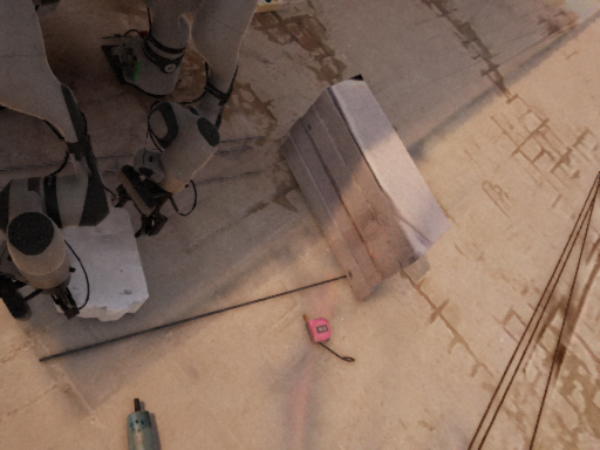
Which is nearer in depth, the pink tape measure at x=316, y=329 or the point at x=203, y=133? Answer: The point at x=203, y=133
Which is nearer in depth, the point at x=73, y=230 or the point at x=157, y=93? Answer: The point at x=73, y=230
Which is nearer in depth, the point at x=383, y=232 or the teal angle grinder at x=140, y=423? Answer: The teal angle grinder at x=140, y=423
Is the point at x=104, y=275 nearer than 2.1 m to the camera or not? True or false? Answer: True
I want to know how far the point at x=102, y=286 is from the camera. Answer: Approx. 1.20 m
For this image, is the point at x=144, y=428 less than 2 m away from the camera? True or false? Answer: True
